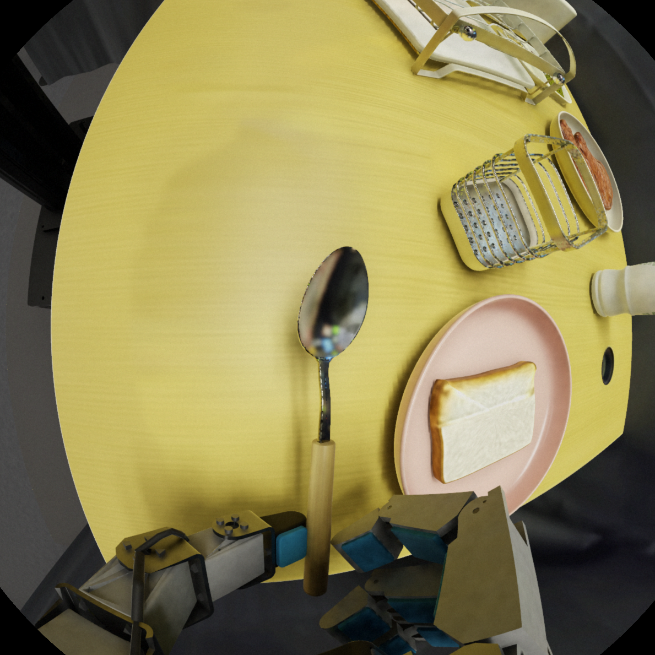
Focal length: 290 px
quick check: the wire basket at column 496, row 229 or pixel column 48, row 303 closer to cam?
Answer: wire basket at column 496, row 229
the depth at the spoon at column 336, row 312? [meters] No need to be exact. Number only.
Answer: 0.13
Is the gap between the camera and the dish rack at column 443, row 24 smaller than 0.069 m? Answer yes or no.
Answer: no
How far is pixel column 334, row 567 from where the picture was taken? [meters] No need to be exact. Number only.
Answer: 0.19
Can you measure the wire basket at column 496, row 229 to the spoon at column 336, row 312? [meters] No need to be exact. Number only.
Answer: 0.18
Pixel column 360, row 28 — depth? [meters] No need to be exact. Number only.
Answer: 0.21
Does pixel column 485, row 179 appear closer to the camera than pixel column 576, row 463 in this picture? Answer yes or no.
Answer: yes
0.4 m — is pixel column 221, row 104 closer than that to the camera? Answer yes or no.
Answer: yes
